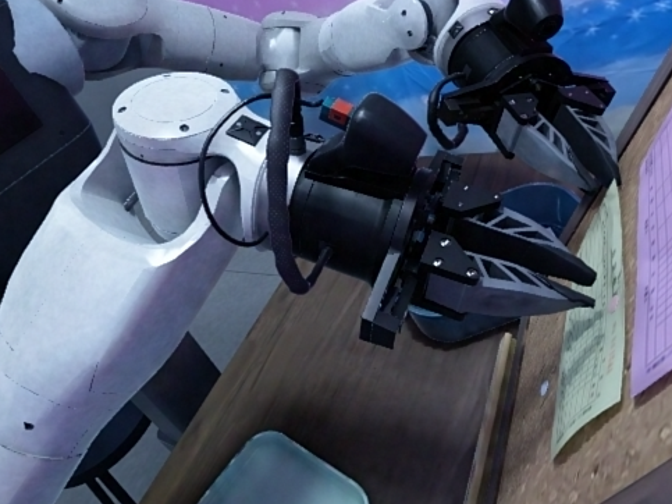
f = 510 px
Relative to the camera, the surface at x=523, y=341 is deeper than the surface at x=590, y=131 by 4.8 in.
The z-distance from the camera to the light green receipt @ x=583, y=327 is 12.6 in.
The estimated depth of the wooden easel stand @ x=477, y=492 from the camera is 16.8 in.
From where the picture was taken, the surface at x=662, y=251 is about 9.6 in away.
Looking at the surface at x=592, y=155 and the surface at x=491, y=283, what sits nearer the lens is the surface at x=491, y=283.
